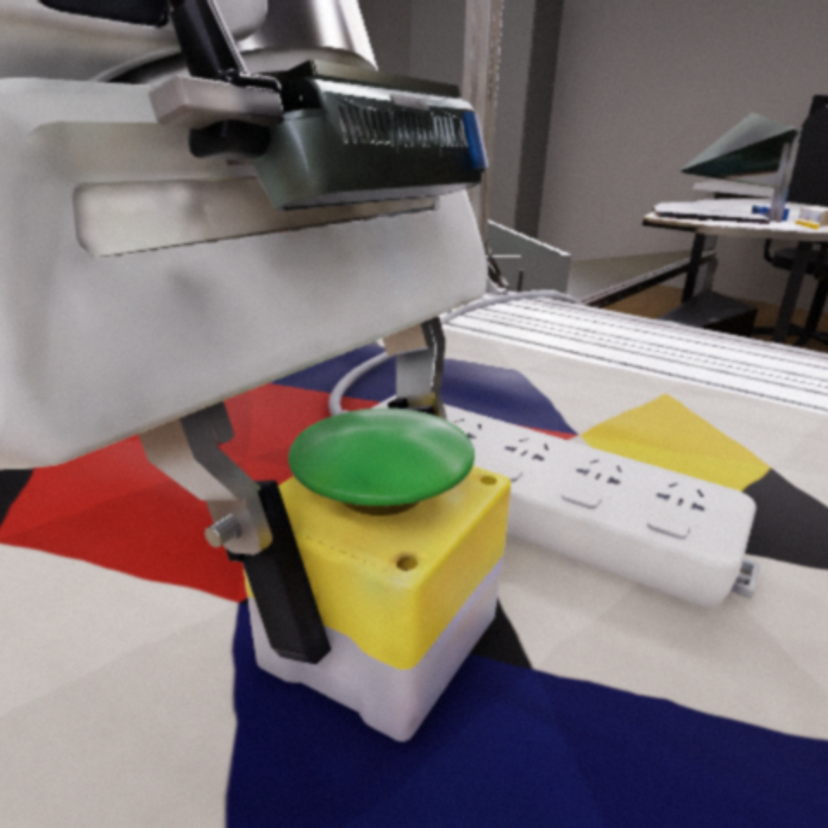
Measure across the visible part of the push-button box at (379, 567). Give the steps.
Physical size ≈ 10.3 cm
Opposite edges: (333, 700), (433, 416)
Apparent size = sqrt((433 - 333)^2 + (700 - 416)^2) = 301 px
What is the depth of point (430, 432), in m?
0.207
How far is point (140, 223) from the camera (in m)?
0.147
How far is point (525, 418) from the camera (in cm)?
45.3
